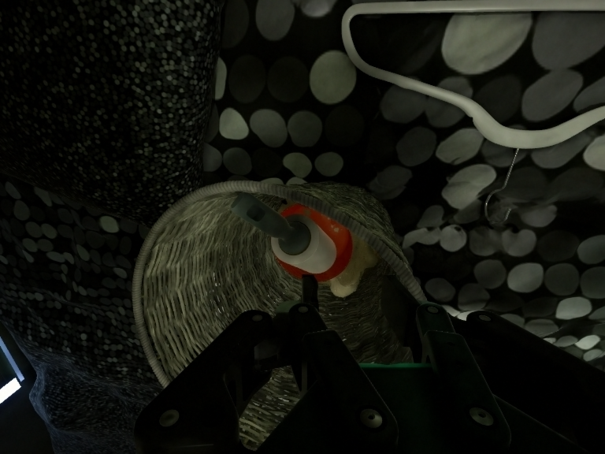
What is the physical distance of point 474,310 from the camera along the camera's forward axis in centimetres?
42.9

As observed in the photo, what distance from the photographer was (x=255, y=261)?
1.481ft

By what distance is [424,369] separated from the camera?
0.091 meters

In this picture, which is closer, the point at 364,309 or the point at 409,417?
the point at 409,417

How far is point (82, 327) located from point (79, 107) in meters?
0.674

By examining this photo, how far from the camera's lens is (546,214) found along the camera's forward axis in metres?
0.375

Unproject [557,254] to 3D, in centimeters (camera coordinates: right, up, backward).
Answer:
(32.7, -3.6, -37.4)

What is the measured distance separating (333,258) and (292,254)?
0.095 meters

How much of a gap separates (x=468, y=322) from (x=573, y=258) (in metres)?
0.384

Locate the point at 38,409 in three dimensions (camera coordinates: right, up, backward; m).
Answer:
(-0.904, -0.624, -0.997)

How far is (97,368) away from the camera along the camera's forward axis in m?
0.795

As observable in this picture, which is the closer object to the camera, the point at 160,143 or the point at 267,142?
the point at 160,143

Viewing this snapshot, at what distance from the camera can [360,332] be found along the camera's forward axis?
0.382 metres

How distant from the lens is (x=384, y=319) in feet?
1.153

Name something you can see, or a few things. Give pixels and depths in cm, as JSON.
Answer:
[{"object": "white clothes hanger", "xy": [489, 133], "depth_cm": 34.1}]

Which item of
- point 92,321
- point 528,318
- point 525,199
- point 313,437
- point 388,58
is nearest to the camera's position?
point 313,437

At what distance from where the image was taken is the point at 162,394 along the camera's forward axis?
76 millimetres

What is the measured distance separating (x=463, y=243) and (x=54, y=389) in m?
1.255
